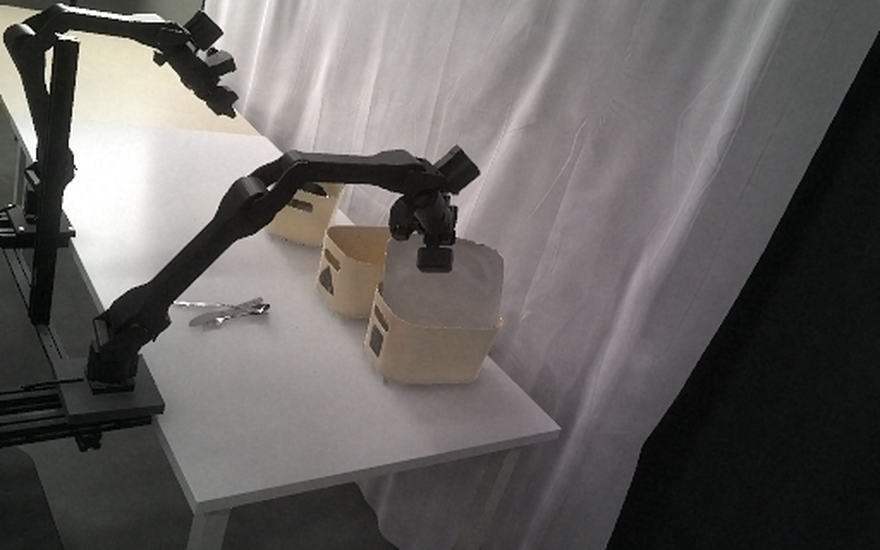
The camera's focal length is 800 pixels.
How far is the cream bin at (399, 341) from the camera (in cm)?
160.7
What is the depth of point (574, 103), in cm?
164.5
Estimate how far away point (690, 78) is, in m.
1.448
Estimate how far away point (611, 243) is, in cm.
158.0
